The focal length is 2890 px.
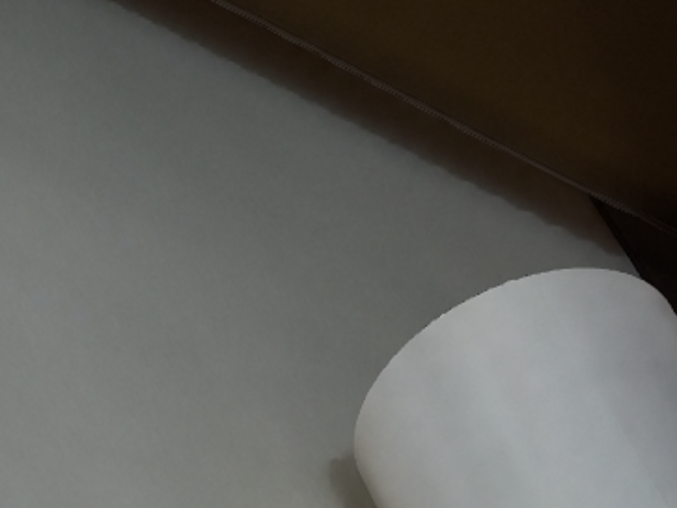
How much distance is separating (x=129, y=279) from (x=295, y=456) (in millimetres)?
82

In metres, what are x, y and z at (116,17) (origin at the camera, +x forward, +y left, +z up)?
(1.158, 0.089, 0.094)

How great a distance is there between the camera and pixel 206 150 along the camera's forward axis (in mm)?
1123

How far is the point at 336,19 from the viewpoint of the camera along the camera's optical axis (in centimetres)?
119.4

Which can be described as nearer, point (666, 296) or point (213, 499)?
point (213, 499)

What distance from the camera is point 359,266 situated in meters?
1.151

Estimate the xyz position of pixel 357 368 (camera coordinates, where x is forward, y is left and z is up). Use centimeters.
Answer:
(107.1, -0.7, -4.3)

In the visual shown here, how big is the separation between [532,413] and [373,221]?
32.7cm

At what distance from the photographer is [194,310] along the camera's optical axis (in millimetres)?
1002

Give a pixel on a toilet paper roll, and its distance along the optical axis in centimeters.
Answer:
[482,473], 88.4 centimeters

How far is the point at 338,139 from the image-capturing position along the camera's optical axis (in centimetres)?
124.7

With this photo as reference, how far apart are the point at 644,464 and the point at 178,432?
154 mm

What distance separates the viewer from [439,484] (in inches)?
35.27

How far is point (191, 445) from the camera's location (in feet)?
3.027

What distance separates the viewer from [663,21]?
127.2 cm

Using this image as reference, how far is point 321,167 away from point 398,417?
30.3 centimetres
